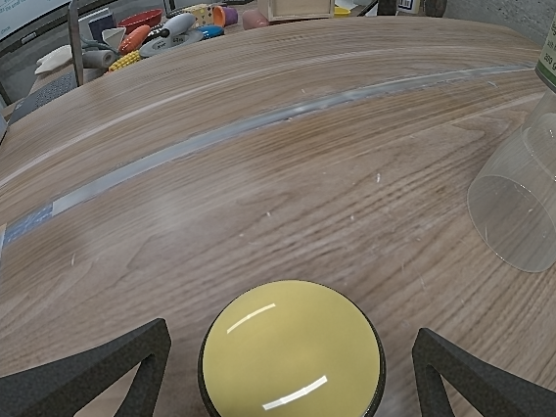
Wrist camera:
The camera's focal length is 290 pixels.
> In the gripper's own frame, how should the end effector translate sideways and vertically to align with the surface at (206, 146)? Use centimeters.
left: 7.5 centimeters; up: 5.2 centimeters
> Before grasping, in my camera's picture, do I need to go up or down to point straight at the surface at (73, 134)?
up
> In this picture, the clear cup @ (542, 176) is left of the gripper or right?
right
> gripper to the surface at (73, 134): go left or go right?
left
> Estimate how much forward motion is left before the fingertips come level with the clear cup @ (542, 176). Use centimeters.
~4.7 centimeters
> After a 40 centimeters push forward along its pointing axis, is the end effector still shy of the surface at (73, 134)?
no
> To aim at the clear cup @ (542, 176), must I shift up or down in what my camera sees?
up
